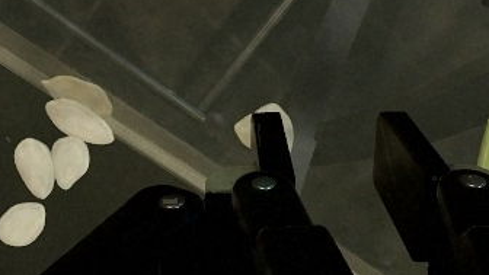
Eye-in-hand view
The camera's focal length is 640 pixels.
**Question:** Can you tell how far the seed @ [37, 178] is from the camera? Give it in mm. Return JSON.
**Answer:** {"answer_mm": 193}

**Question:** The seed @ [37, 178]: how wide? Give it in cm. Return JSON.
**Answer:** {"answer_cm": 1.1}

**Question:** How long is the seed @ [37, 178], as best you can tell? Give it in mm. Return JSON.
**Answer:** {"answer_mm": 19}

